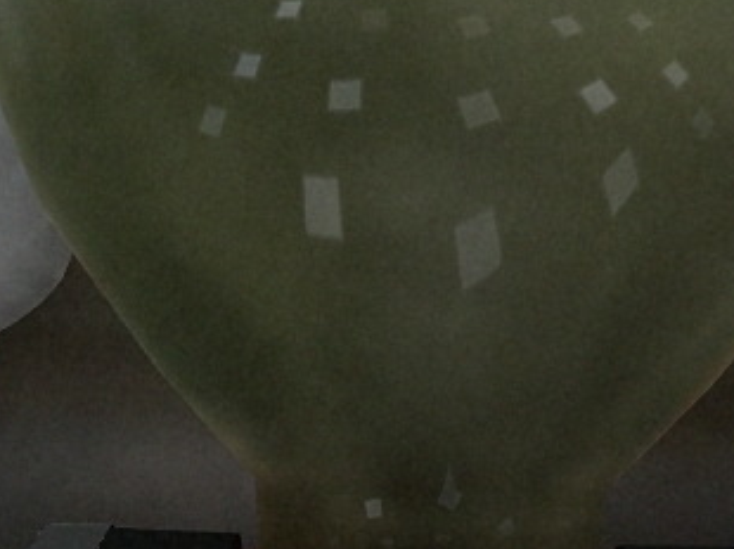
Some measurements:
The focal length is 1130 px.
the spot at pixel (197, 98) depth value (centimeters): 6.7
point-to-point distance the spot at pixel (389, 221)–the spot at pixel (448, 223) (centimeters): 0.4
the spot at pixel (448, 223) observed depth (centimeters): 6.6
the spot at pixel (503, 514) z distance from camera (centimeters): 7.9
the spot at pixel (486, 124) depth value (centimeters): 6.3
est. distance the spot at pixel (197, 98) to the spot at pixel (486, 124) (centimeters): 1.7
